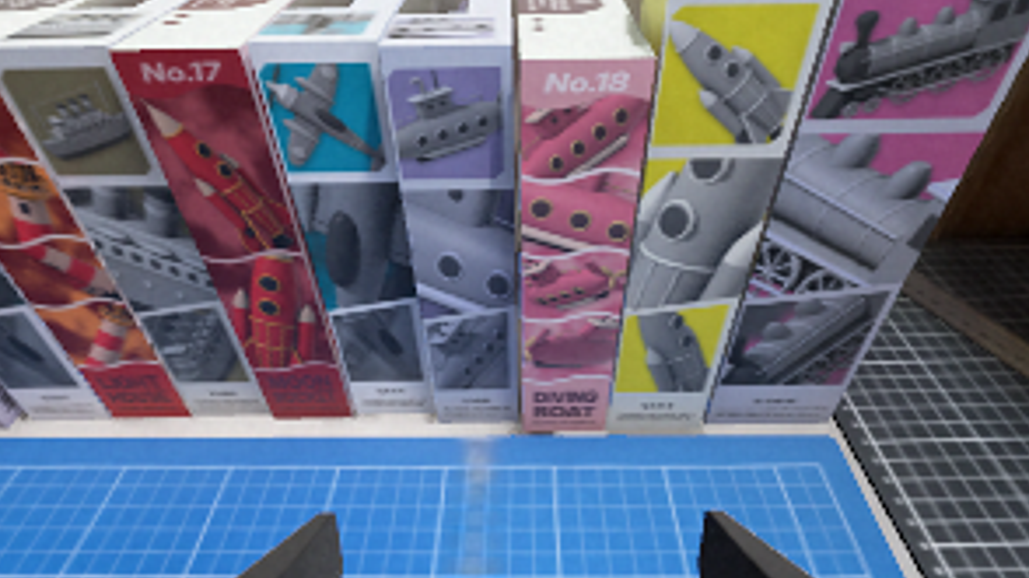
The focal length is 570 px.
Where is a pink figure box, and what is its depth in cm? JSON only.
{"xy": [572, 338], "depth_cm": 24.0}
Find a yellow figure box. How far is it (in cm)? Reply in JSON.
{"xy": [705, 110], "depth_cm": 17.9}
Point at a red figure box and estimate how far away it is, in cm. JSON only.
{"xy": [232, 176], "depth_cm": 20.2}
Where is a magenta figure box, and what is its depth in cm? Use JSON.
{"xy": [866, 117], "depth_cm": 18.2}
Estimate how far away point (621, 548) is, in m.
0.235
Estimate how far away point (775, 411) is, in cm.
27.7
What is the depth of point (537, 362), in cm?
25.0
